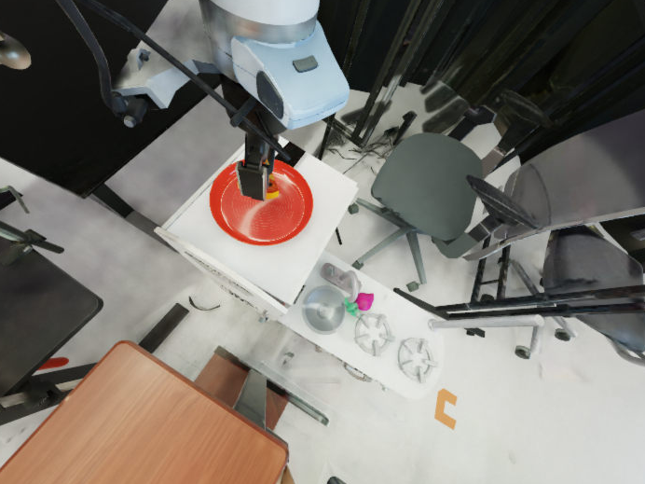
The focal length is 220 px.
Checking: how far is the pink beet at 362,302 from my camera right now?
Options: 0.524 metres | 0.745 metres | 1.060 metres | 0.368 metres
0.745 metres
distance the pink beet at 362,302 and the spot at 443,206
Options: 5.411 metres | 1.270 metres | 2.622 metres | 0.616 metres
0.616 metres
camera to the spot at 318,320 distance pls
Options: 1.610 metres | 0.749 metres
0.749 metres
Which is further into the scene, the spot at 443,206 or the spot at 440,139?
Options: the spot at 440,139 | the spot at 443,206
the spot at 440,139
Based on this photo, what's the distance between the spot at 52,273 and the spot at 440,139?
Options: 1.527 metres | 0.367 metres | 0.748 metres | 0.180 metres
1.527 metres
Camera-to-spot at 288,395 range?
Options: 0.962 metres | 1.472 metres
0.962 metres
